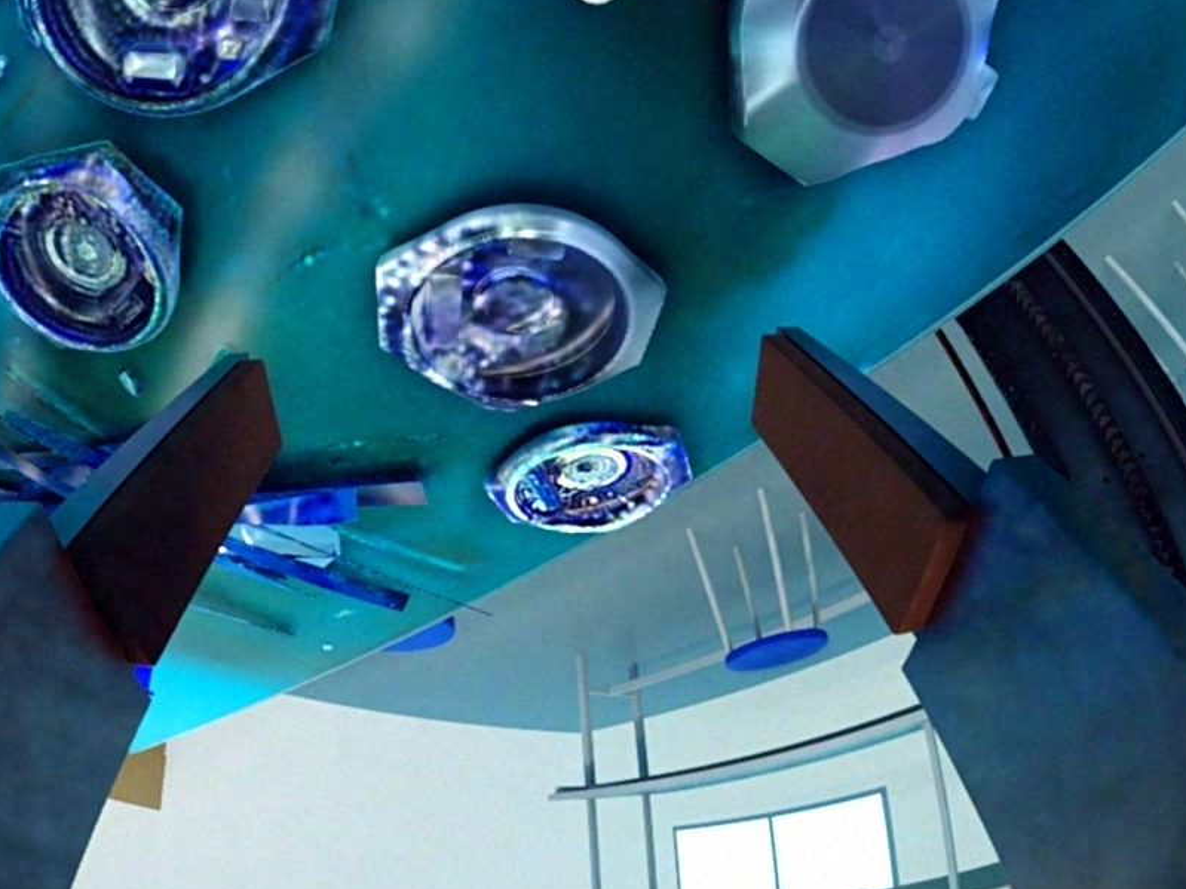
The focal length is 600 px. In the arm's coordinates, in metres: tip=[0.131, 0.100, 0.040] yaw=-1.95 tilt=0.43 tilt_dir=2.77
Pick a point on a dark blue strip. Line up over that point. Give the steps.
Dark blue strip: at (389, 595)
Spot straight below the gripper: (508, 246)
Gap right in the image ~ -0.056 m
Gap up in the image ~ -0.162 m
Image right, in the arm's axes = (cos(yaw), sin(yaw)) = (cos(-1.95), sin(-1.95)) = (-0.370, -0.929)
Image up, in the arm's axes = (-sin(yaw), cos(yaw)) = (0.929, -0.370)
Move = gap right * image right + gap up * image up = -0.056 * (-0.370, -0.929) + (-0.162) * (0.929, -0.370) = (-0.130, 0.112) m
Target = tip + move = (0.131, 0.100) + (-0.130, 0.112) = (0.001, 0.212) m
Length of the move = sqrt((-0.130)**2 + 0.112**2) = 0.172 m
Lined up before moving (within 0.02 m)? 0.172 >= 0.02, so no
